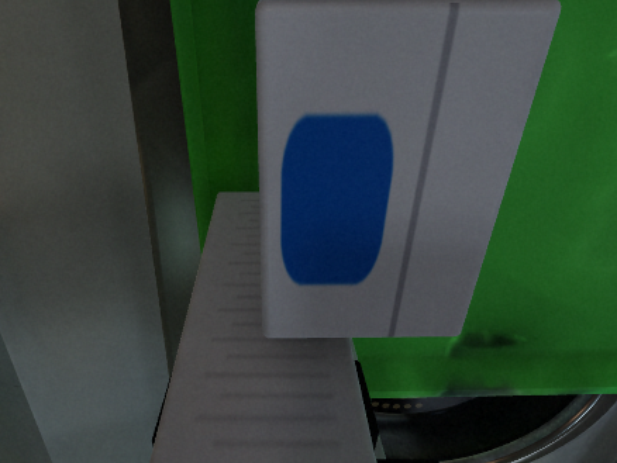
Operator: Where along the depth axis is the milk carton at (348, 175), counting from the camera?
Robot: 6.1 centimetres
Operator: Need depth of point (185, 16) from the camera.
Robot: 11.8 centimetres
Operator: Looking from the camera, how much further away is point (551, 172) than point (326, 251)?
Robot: 11.7 centimetres
